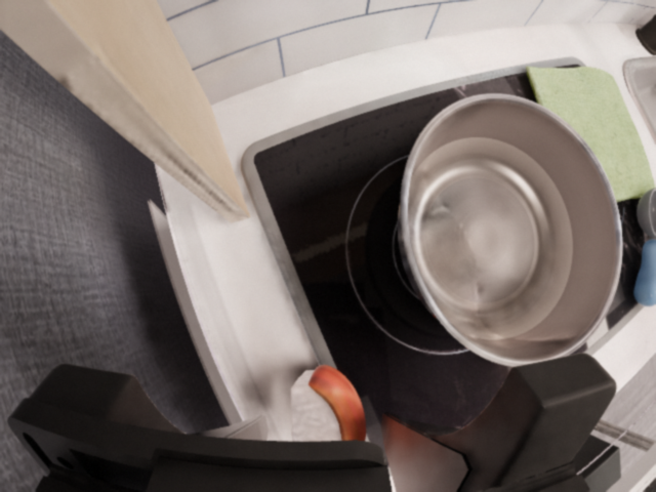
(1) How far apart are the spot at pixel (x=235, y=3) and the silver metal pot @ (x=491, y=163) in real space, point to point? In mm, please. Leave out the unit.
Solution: 155
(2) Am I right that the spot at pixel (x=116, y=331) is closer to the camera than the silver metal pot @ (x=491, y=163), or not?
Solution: Nope.
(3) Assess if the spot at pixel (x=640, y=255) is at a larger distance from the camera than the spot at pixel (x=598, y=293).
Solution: Yep.
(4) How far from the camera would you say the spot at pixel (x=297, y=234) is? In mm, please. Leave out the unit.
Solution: 167
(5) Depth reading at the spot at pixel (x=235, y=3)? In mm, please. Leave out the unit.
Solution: 115
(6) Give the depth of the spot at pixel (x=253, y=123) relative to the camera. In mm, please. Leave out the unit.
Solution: 179
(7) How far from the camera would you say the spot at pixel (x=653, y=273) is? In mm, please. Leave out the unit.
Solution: 151
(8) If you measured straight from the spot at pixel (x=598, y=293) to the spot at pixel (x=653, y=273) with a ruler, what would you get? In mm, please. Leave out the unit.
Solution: 90
